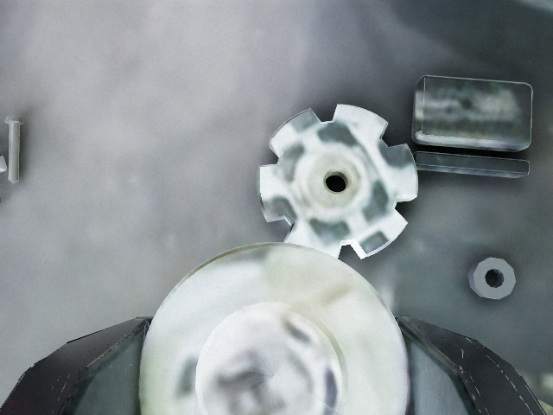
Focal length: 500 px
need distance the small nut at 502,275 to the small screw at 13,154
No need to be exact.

14 centimetres

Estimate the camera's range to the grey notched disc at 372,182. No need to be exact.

13 centimetres

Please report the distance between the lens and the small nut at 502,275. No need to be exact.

13 centimetres

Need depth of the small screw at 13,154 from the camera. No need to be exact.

14 centimetres

